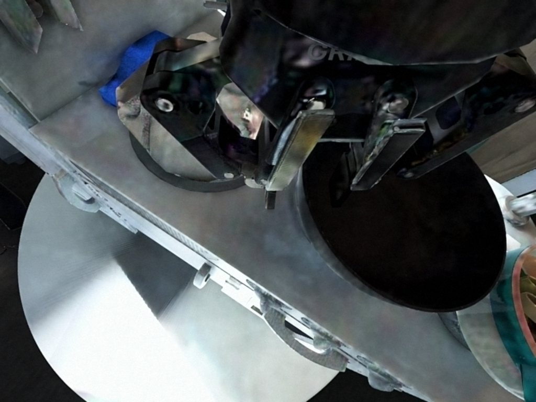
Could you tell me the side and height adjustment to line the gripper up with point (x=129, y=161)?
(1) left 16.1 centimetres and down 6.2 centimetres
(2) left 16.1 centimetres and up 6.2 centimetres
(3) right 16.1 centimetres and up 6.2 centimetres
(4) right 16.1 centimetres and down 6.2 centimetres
(2) left 16.1 centimetres and up 6.2 centimetres

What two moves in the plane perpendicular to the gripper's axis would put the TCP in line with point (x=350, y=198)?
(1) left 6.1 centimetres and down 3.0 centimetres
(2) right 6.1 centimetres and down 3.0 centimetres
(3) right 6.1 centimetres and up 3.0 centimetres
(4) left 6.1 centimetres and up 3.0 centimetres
(3) right 6.1 centimetres and up 3.0 centimetres

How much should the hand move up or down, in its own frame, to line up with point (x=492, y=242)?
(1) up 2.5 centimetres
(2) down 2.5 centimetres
(2) down 2.5 centimetres

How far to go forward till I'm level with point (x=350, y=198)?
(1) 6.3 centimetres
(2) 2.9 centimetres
(1) 6.3 centimetres

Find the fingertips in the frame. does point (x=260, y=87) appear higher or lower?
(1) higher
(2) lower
(1) higher

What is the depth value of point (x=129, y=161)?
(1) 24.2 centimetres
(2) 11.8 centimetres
(1) 24.2 centimetres

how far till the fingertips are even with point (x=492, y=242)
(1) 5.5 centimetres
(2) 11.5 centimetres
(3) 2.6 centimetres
(3) 2.6 centimetres

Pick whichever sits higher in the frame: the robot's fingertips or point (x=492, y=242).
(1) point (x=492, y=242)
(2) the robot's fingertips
(2) the robot's fingertips

